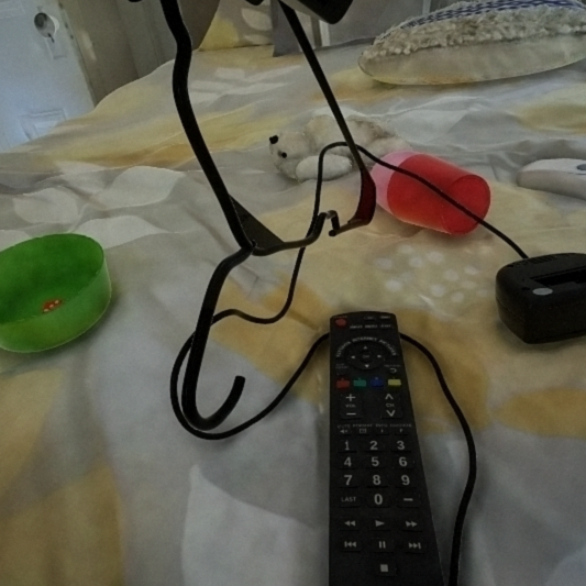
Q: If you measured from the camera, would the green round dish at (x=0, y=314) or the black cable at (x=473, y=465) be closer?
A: The black cable.
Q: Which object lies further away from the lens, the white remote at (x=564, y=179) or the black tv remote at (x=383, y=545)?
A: I think the white remote.
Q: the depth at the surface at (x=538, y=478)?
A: About 25.5cm.
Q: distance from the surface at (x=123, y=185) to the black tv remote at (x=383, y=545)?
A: Close to 56.9cm.
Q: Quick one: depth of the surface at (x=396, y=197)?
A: It's roughly 49.4cm from the lens.
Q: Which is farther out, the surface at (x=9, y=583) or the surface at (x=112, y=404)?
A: My answer is the surface at (x=112, y=404).
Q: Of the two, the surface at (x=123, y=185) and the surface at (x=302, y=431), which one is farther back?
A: I think the surface at (x=123, y=185).
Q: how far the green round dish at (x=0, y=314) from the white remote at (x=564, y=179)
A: I'd say 60.1cm.
